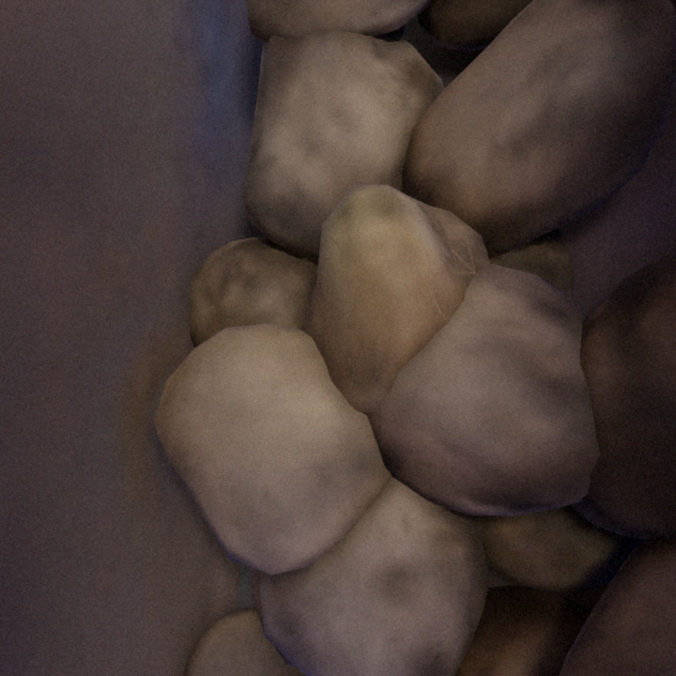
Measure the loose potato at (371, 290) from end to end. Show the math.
Actual size ~ 3.8 cm
Edge pixels: (322, 355), (436, 207)
Size in pixels = sqrt((436 - 322)**2 + (355 - 207)**2) = 187 px
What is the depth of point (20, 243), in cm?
17.0
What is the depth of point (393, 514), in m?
0.17
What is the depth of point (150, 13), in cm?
20.5
